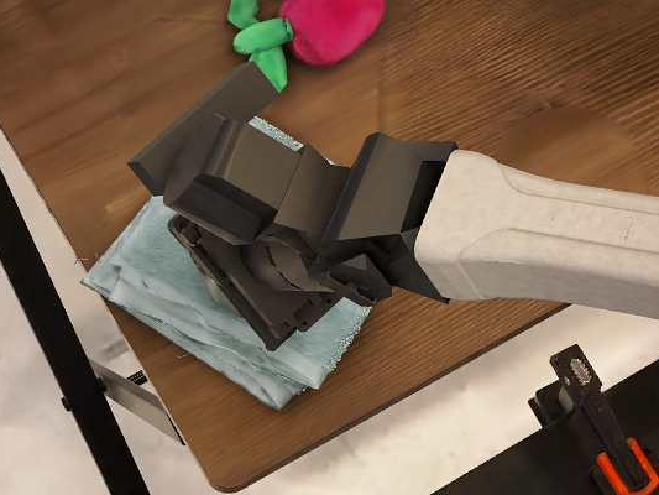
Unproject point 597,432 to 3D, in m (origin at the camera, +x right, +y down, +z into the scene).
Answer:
(0.176, 0.121, 1.455)

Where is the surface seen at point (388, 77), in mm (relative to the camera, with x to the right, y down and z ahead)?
(43, -123, 1609)

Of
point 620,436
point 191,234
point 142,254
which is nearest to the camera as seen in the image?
point 191,234

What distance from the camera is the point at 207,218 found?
119.8 cm

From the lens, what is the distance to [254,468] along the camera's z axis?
1497mm

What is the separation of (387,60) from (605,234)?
0.56 m

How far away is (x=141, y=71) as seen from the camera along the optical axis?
1.61 metres

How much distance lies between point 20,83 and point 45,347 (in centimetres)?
27.5

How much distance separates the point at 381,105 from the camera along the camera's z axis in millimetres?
1600

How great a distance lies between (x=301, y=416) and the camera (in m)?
1.51

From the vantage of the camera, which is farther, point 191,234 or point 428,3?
point 428,3

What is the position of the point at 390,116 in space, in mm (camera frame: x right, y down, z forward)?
(44, -94, 1597)

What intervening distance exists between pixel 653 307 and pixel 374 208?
0.507 feet

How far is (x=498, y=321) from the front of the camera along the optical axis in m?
1.54

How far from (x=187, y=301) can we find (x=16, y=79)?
0.22 meters

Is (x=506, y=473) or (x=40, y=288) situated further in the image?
(x=40, y=288)

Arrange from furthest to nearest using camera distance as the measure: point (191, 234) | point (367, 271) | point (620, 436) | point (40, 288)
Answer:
point (40, 288) → point (620, 436) → point (191, 234) → point (367, 271)

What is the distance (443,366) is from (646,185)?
0.661 feet

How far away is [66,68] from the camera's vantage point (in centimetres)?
160.7

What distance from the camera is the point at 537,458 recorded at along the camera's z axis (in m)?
1.47

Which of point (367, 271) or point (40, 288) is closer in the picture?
point (367, 271)

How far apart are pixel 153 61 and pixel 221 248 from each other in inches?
13.63

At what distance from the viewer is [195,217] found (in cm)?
120.1
